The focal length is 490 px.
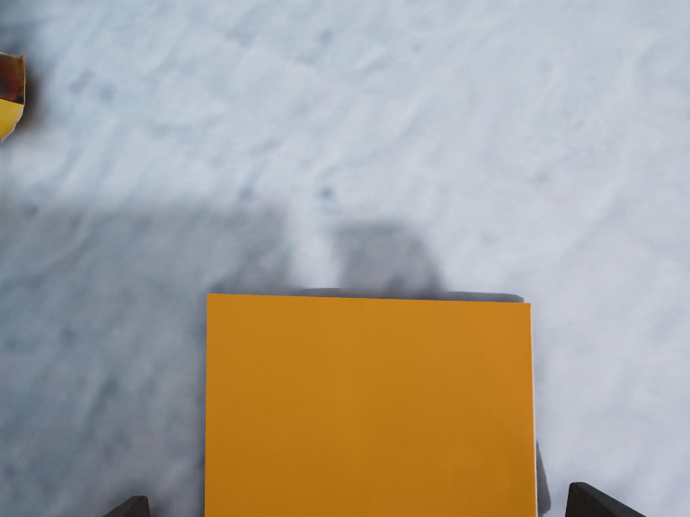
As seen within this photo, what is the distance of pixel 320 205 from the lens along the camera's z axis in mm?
117

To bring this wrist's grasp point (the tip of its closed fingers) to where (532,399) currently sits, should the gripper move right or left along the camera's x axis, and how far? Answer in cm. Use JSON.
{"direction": "right", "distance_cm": 3.9}

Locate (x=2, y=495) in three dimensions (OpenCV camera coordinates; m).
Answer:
(-0.079, 0.055, 0.112)

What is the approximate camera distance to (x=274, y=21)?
121mm

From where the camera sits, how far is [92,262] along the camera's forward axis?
0.116 meters

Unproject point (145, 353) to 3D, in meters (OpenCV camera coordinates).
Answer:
(-0.047, 0.022, 0.114)

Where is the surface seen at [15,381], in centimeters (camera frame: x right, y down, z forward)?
(-7.8, 2.9, 11.5)

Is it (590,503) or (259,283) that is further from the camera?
(259,283)

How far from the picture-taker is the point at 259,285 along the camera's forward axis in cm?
11.5

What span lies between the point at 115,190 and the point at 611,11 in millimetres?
128

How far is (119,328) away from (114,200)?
3.1 cm

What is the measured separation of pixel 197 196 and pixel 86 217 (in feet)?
0.090

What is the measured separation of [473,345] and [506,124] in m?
0.053

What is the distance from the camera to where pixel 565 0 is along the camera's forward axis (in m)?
0.118

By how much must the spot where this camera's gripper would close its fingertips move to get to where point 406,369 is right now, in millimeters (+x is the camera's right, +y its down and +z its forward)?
(11, -29, 6)

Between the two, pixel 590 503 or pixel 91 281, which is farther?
pixel 91 281

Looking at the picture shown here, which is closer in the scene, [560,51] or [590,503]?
[590,503]

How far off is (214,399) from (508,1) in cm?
11.9

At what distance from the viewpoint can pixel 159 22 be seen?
122 mm

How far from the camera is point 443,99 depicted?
118 millimetres

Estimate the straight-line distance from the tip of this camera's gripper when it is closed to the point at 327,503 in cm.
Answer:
0.7

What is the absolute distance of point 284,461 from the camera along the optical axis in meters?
0.108

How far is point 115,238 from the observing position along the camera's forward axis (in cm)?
11.7

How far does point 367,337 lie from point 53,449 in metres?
0.078
